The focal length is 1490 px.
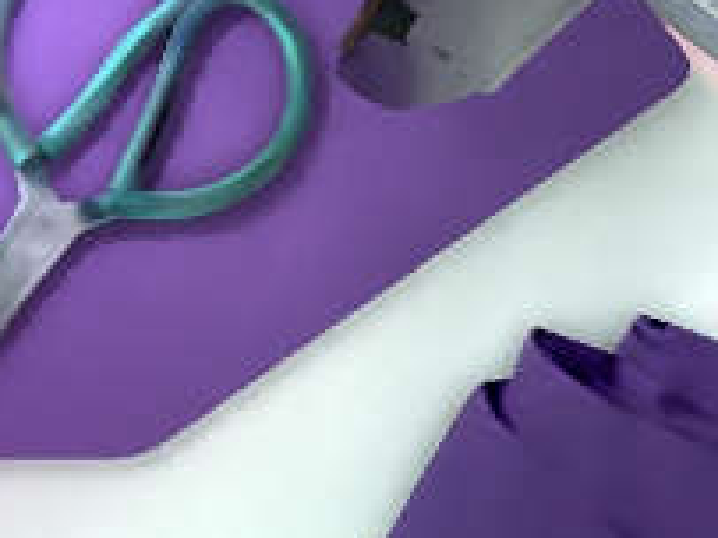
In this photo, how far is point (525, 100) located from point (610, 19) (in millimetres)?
41

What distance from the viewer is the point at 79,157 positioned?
1.584 feet

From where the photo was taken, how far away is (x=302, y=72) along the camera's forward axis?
489 mm

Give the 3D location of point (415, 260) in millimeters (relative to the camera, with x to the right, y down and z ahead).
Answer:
(17, -3, 496)

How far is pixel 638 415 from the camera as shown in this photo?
1.622 feet

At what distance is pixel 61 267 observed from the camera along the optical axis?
1.561 feet

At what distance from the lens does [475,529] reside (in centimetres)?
47.8

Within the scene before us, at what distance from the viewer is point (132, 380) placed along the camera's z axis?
0.474 meters

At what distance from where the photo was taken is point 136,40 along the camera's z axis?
0.482 m

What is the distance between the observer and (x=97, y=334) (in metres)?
0.475

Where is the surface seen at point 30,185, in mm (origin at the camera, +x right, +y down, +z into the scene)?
(-106, -27, 473)
